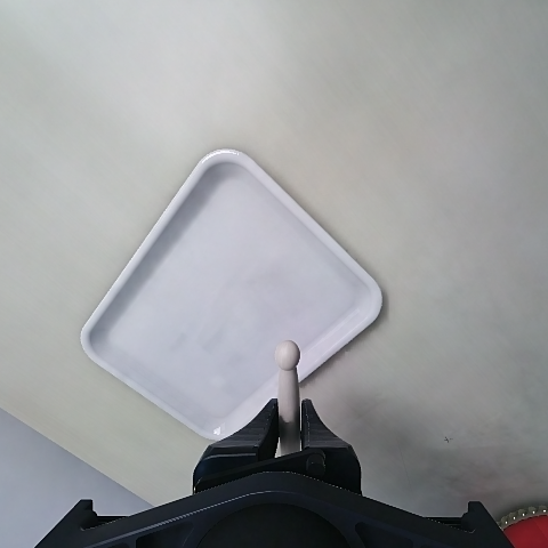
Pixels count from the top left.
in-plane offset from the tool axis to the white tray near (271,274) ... 0.021 metres left, 0.101 metres up.
